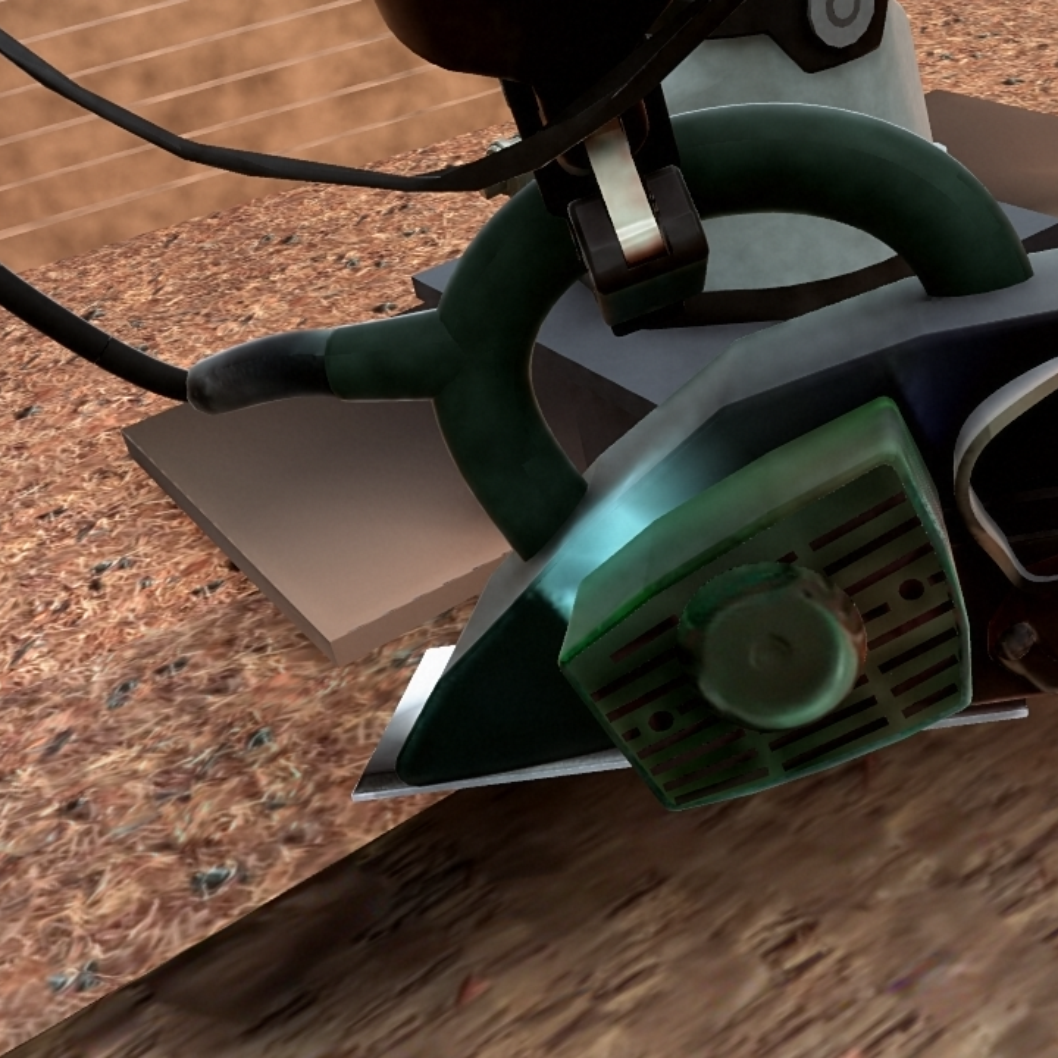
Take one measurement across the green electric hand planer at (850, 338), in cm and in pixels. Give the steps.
Real span ≈ 16.7 cm
Edges: (805, 104), (926, 728)
Span in the image = √((926 − 805)² + (728 − 104)²) = 636 px
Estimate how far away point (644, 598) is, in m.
0.384
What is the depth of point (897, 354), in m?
0.413
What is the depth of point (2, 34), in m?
0.410
